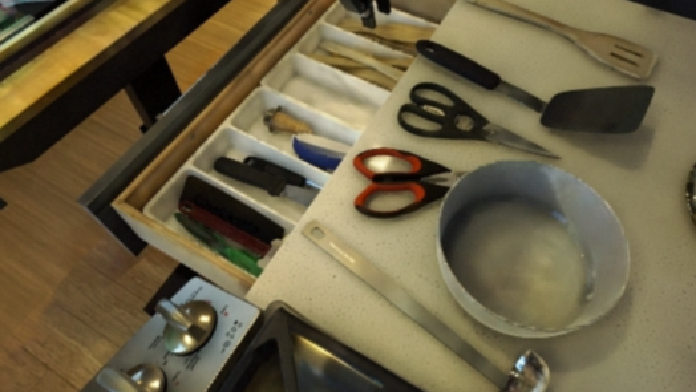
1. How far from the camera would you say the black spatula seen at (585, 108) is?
Around 0.570 m.
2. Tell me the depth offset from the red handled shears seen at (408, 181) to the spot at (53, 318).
Around 0.884 m.
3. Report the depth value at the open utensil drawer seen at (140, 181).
Around 0.658 m.
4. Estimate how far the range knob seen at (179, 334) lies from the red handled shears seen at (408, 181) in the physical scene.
Around 0.283 m.
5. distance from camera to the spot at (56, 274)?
Around 1.497 m.
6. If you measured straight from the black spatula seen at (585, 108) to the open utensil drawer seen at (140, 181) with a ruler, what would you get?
Around 0.586 m.
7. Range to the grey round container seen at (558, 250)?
Around 0.505 m.
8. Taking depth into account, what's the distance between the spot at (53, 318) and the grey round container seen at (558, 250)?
Around 1.457 m.
